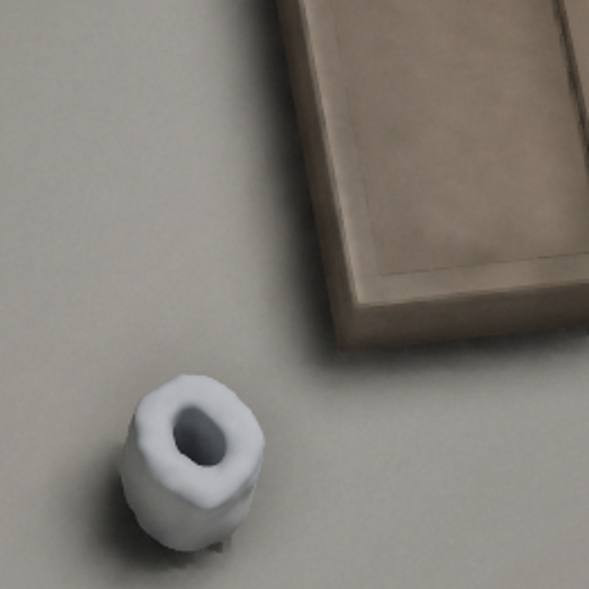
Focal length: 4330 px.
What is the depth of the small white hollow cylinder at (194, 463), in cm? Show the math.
True size ≈ 2.1 cm
Endpoints: (124, 443), (256, 482)
Apparent size = √((256 - 124)² + (482 - 443)²) = 138 px
Depth = focal length × true size / apparent size = 4330 × 2.1 / 138 = 65.9 cm
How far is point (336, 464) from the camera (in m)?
0.662
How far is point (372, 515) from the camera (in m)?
0.660
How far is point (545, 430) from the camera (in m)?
0.670
